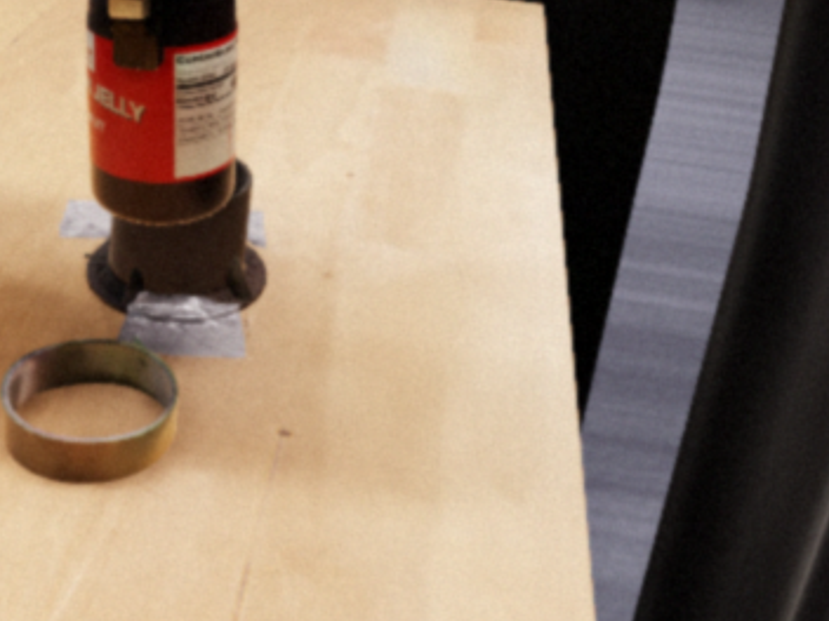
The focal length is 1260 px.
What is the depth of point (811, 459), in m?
1.072
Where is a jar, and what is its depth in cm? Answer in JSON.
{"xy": [177, 128], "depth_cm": 58.8}
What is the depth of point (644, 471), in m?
1.985
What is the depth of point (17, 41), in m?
1.043
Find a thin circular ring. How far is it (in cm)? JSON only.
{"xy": [22, 384], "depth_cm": 61.5}
